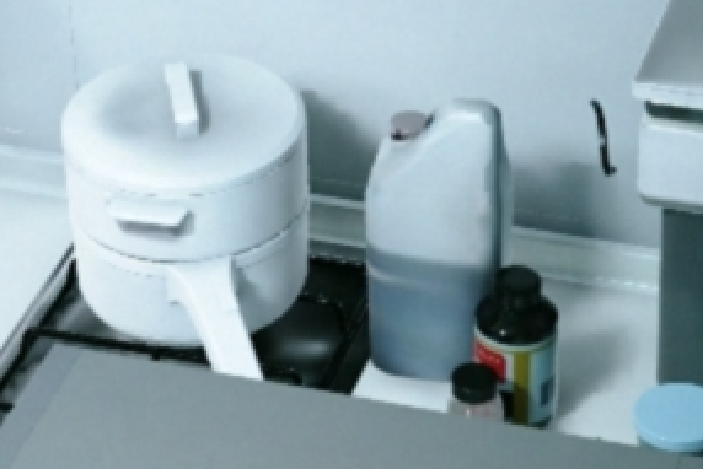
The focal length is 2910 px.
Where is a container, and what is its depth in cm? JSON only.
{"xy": [451, 200], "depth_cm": 223.4}
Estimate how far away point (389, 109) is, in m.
2.44
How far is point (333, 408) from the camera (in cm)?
180.4
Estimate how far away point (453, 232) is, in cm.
224.7
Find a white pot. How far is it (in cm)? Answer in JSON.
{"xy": [146, 276], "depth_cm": 227.1}
